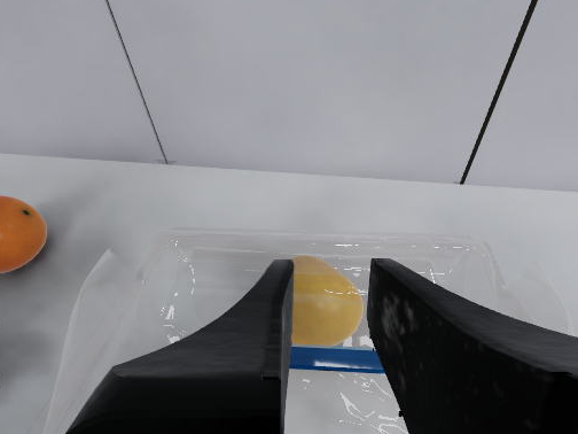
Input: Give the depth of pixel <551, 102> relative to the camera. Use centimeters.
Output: 32.8 centimeters
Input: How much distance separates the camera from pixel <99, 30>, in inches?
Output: 14.4 inches
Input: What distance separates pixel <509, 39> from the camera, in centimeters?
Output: 29.7 centimeters
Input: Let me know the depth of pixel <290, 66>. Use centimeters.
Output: 35.0 centimeters
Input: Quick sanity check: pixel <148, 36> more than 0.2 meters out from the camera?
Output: yes
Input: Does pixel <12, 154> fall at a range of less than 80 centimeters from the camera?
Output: yes
